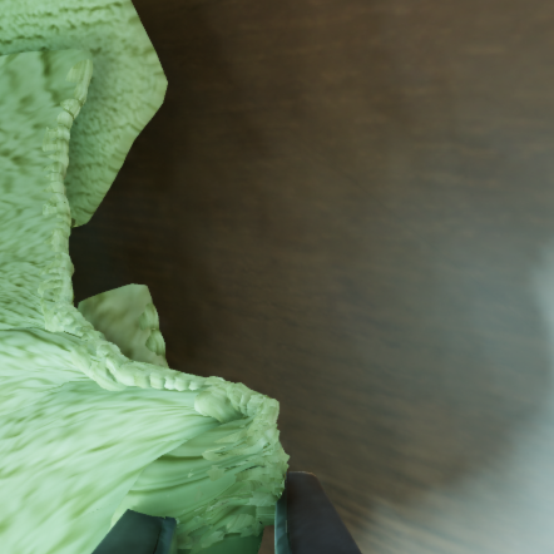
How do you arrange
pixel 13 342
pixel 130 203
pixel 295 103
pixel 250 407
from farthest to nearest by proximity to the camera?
1. pixel 130 203
2. pixel 295 103
3. pixel 13 342
4. pixel 250 407

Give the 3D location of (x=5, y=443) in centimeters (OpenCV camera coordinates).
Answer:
(-3.6, 2.2, 11.0)

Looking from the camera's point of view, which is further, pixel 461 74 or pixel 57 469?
pixel 461 74

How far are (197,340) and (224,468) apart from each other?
0.139 metres

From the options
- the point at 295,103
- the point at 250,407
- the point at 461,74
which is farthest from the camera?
the point at 295,103

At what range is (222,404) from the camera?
0.300 feet

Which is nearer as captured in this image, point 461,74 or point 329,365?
point 461,74

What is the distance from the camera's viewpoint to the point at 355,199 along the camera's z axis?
167 millimetres

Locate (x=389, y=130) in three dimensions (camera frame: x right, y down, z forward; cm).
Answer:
(2.1, -2.8, 15.6)

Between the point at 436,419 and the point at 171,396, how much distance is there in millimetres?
88

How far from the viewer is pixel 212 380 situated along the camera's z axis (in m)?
0.095

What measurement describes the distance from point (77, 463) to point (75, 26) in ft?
0.282

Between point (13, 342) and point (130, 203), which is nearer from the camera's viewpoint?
point (13, 342)

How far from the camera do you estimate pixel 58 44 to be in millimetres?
154

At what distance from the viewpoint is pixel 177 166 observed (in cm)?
20.6

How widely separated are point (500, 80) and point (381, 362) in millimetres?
67

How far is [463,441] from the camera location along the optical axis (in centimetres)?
16.7

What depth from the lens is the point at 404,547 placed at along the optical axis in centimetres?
19.0

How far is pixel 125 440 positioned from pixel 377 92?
8.6 cm

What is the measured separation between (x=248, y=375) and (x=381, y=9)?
0.101m

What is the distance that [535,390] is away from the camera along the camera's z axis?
0.494ft

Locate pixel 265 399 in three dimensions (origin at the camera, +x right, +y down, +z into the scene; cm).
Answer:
(-0.1, 1.3, 9.0)

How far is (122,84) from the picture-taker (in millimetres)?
152
